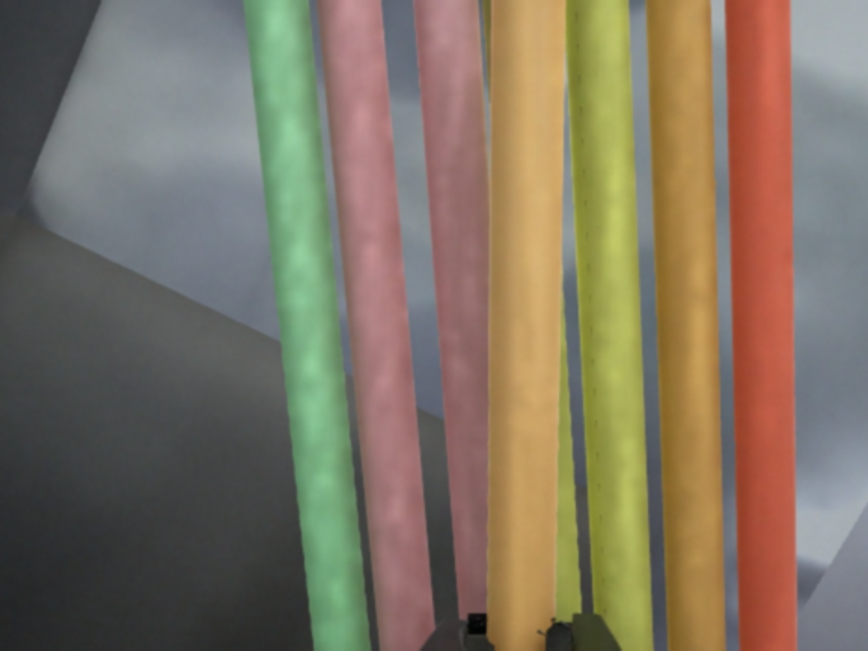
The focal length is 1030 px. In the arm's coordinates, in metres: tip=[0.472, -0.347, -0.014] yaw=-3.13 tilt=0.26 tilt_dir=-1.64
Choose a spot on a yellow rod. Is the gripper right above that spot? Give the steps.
Yellow rod: pixel (615, 362)
Going straight down, the gripper lands at: (524, 596)
Gap right in the picture ≈ 0.008 m
Gap up in the picture ≈ 0.027 m
Picture right, in the arm's axes = (cos(yaw), sin(yaw)) = (cos(-3.13), sin(-3.13)) = (-1.000, -0.012)
Picture up, in the arm's axes = (-sin(yaw), cos(yaw)) = (0.012, -1.000)
Move = gap right * picture right + gap up * picture up = 0.008 * (-1.000, -0.012) + 0.027 * (0.012, -1.000) = (-0.008, -0.027) m
Target = tip + move = (0.472, -0.347) + (-0.008, -0.027) = (0.464, -0.374) m
Distance to move = sqrt((-0.008)^2 + (-0.027)^2) = 0.028 m
Lined up (within 0.02 m)? 0.028 >= 0.02, so no
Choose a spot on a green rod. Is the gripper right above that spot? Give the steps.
Green rod: pixel (329, 594)
Going straight down, the gripper lands at: (524, 596)
Gap right in the picture ≈ -0.020 m
Gap up in the picture ≈ 0.003 m
Picture right, in the arm's axes = (cos(yaw), sin(yaw)) = (cos(-3.13), sin(-3.13)) = (-1.000, -0.012)
Picture up, in the arm's axes = (-sin(yaw), cos(yaw)) = (0.012, -1.000)
Move = gap right * picture right + gap up * picture up = -0.020 * (-1.000, -0.012) + 0.003 * (0.012, -1.000) = (0.020, -0.003) m
Target = tip + move = (0.472, -0.347) + (0.020, -0.003) = (0.492, -0.350) m
Distance to move = sqrt(0.020^2 + (-0.003)^2) = 0.02022 m
Lined up (within 0.02 m)? 0.02022 >= 0.02, so no
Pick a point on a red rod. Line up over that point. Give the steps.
Red rod: pixel (770, 80)
Going straight down, the gripper lands at: (524, 596)
Gap right in the picture ≈ 0.022 m
Gap up in the picture ≈ 0.054 m
Picture right, in the arm's axes = (cos(yaw), sin(yaw)) = (cos(-3.13), sin(-3.13)) = (-1.000, -0.012)
Picture up, in the arm's axes = (-sin(yaw), cos(yaw)) = (0.012, -1.000)
Move = gap right * picture right + gap up * picture up = 0.022 * (-1.000, -0.012) + 0.054 * (0.012, -1.000) = (-0.021, -0.054) m
Target = tip + move = (0.472, -0.347) + (-0.021, -0.054) = (0.451, -0.401) m
Distance to move = sqrt((-0.021)^2 + (-0.054)^2) = 0.058 m
Lined up before the move (within 0.02 m)? 0.058 >= 0.02, so no
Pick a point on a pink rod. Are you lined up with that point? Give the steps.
Pink rod: pixel (362, 21)
Going straight down, the gripper lands at: (524, 596)
Gap right in the picture ≈ -0.015 m
Gap up in the picture ≈ 0.058 m
Picture right, in the arm's axes = (cos(yaw), sin(yaw)) = (cos(-3.13), sin(-3.13)) = (-1.000, -0.012)
Picture up, in the arm's axes = (-sin(yaw), cos(yaw)) = (0.012, -1.000)
Move = gap right * picture right + gap up * picture up = -0.015 * (-1.000, -0.012) + 0.058 * (0.012, -1.000) = (0.016, -0.058) m
Target = tip + move = (0.472, -0.347) + (0.016, -0.058) = (0.488, -0.405) m
Distance to move = sqrt(0.016^2 + (-0.058)^2) = 0.060 m
Lined up (within 0.02 m)? 0.060 >= 0.02, so no
